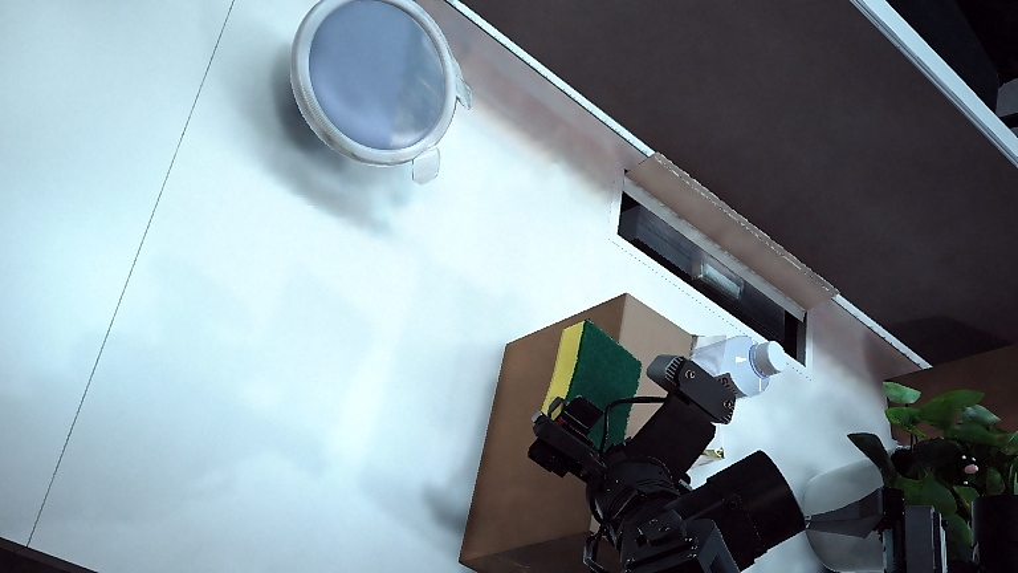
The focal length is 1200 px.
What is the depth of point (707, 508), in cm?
76.3
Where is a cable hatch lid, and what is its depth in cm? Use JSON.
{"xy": [676, 187], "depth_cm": 144.9}
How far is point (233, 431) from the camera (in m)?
0.967
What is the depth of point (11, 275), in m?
0.879
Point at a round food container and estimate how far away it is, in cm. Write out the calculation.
Pixel: (381, 116)
Opposite edges: (294, 36), (453, 115)
Size in the image = sqrt((453 - 294)**2 + (115 - 36)**2) = 178 px
Physical size ~ 16.4 cm
Distance from the camera = focal length * physical size / size in the image = 1200 * 16.4 / 178 = 110.6 cm
